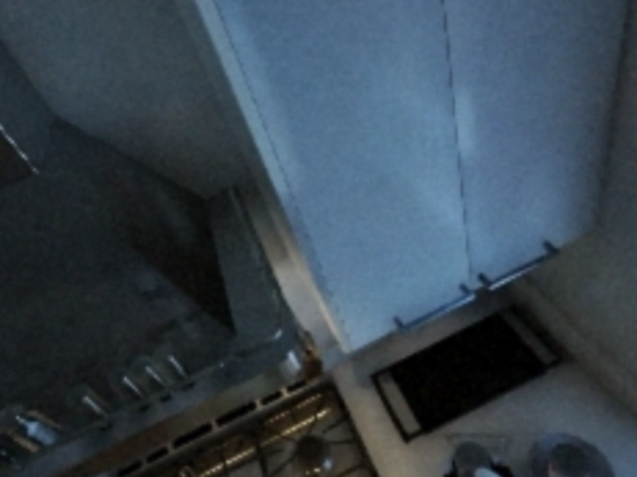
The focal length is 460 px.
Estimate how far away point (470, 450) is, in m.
1.039
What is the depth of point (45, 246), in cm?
68.1
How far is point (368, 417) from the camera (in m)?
1.357
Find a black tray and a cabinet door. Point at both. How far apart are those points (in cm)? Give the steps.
Black tray: pixel (434, 392), depth ≈ 133.1 cm
Cabinet door: pixel (368, 42), depth ≈ 61.7 cm
Difference across the image ≈ 86.2 cm
Depth difference = 133.1 - 61.7 = 71.4 cm
Total distance = √(difference across the image² + depth difference²) = √(86.2² + 71.4²) = 111.9 cm
